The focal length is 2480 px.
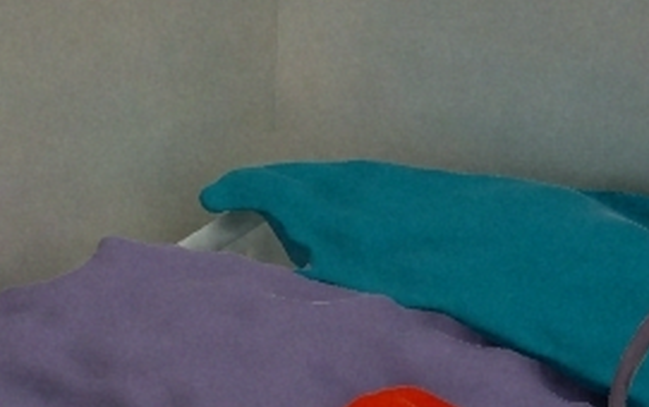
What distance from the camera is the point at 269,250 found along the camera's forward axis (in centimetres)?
101.2

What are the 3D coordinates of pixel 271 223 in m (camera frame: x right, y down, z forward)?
(-0.021, 0.008, 0.991)

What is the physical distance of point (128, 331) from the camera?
877 mm

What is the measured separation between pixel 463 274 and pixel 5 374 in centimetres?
16.8

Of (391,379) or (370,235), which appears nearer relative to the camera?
(391,379)

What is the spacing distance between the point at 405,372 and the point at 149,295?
0.347 ft

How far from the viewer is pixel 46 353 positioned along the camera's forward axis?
2.871 ft

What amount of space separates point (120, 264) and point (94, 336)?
41 mm

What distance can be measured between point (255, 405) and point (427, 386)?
0.059 metres

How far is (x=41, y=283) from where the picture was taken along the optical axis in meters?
0.915

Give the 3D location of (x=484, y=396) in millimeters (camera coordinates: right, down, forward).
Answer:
(54, 65, 834)

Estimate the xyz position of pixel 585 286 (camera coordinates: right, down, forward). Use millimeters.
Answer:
(92, 29, 876)

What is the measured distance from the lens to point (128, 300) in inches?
35.28

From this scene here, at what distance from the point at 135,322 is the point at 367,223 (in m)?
0.113

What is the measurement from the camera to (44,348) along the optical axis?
877 millimetres

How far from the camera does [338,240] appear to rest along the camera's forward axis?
95.0 cm

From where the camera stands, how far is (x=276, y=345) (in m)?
0.858

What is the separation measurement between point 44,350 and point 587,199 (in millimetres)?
226

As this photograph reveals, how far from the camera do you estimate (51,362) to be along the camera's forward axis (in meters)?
0.872
